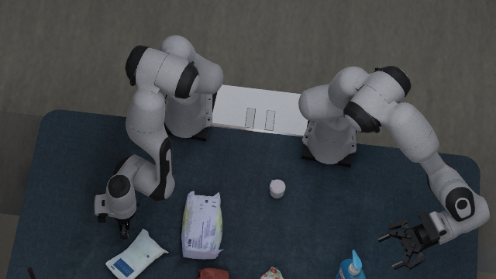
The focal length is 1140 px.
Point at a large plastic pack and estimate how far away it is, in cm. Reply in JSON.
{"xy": [204, 223], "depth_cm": 367.7}
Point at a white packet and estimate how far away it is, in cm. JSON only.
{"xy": [146, 252], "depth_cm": 370.3}
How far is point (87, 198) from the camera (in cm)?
381.3
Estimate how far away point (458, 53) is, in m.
4.950
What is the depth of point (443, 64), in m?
4.924
